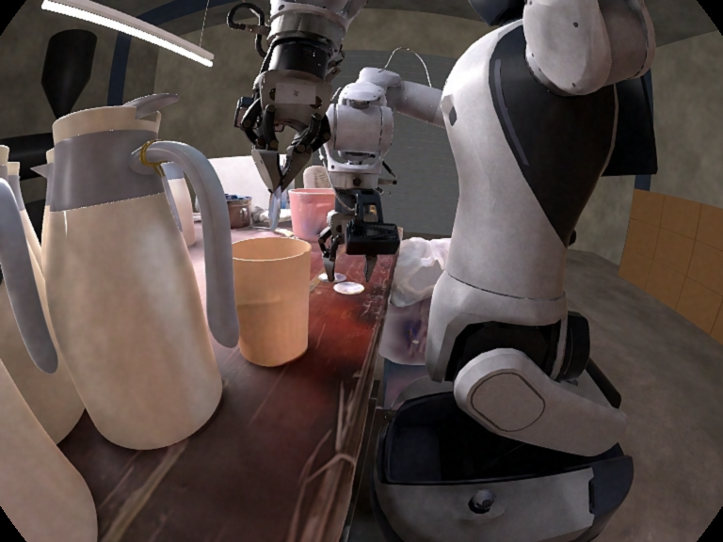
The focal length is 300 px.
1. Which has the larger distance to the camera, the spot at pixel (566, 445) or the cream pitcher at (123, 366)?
The spot at pixel (566, 445), it's more distant.
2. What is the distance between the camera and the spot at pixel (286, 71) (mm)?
Estimated at 220 mm.
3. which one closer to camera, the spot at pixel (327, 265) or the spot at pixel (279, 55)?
It's the spot at pixel (279, 55).
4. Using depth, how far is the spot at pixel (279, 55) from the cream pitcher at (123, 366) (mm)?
Close to 282 mm.
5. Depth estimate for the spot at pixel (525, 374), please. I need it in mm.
Its depth is about 376 mm.
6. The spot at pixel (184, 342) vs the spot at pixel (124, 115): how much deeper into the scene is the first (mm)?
Something like 58 mm.
